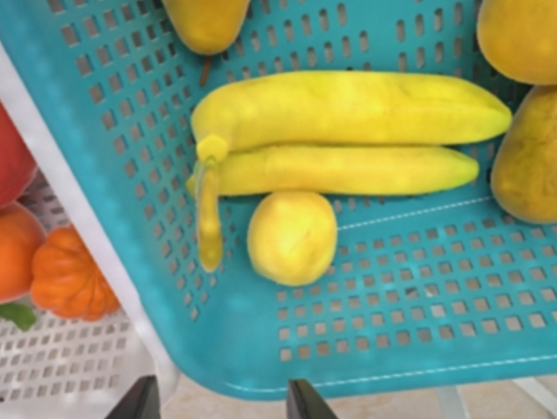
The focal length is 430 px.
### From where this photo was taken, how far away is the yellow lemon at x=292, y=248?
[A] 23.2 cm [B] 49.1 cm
[A]

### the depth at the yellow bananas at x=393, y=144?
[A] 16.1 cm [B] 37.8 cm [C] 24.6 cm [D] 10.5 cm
[C]

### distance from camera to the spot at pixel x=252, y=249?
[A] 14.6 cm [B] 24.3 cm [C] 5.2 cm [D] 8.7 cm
[B]

